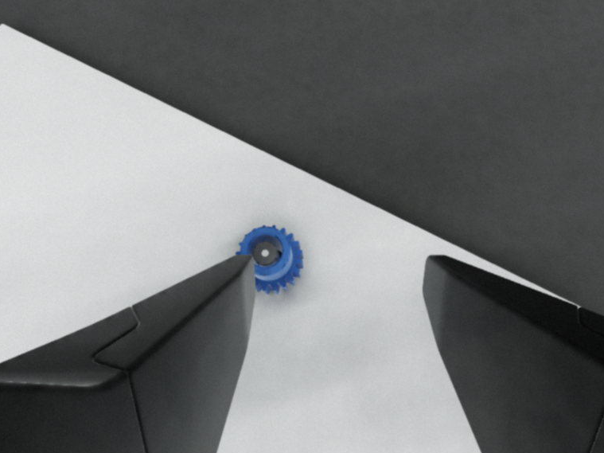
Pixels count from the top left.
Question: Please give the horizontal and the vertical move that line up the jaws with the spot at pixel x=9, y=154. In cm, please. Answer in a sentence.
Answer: Jog 12.4 cm left and 1.8 cm up.

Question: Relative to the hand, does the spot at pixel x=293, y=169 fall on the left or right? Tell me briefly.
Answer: Should be left.

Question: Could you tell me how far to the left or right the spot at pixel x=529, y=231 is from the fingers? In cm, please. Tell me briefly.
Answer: About 7.6 cm right, I think.

